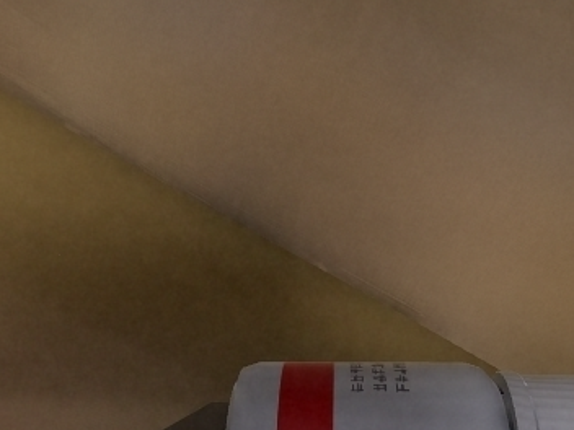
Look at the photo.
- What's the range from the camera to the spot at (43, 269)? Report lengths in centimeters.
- 15.4 centimeters from the camera.
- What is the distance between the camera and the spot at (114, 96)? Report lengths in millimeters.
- The depth is 174 millimeters.
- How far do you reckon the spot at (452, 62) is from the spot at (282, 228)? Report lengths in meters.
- Best guess: 0.054 meters.
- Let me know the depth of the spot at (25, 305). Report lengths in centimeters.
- Around 14.7 centimeters.
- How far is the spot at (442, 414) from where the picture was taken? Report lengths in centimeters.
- 9.0 centimeters from the camera.
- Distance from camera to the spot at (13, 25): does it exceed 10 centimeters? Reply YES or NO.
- YES.
